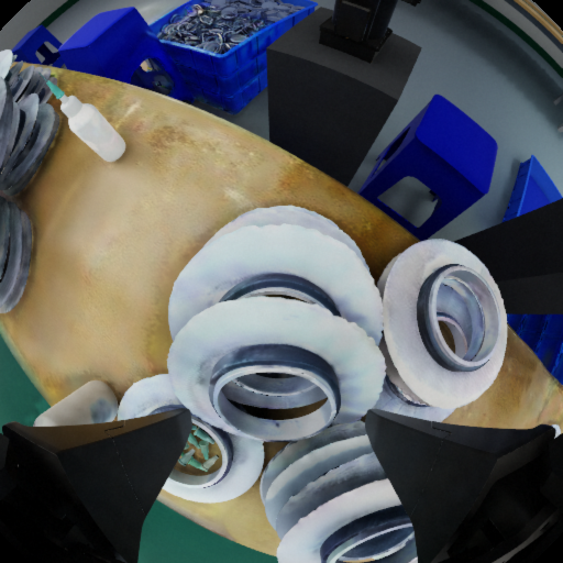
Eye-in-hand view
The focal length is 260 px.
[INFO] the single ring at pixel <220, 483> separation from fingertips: 4.2 inches
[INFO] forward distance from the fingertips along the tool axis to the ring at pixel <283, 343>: 0.4 inches
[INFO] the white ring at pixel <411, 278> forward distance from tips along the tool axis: 1.7 inches
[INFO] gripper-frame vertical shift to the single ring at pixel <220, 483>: Down 3.5 inches
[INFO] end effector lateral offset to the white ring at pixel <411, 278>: Right 3.1 inches
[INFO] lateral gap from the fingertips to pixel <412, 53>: Right 6.1 inches
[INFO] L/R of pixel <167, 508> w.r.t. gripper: Left
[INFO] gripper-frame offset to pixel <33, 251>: Left 9.0 inches; up 3.3 inches; forward 2.6 inches
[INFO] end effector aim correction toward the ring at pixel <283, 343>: Right 0.1 inches; up 1.3 inches
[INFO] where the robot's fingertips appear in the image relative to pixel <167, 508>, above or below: Above
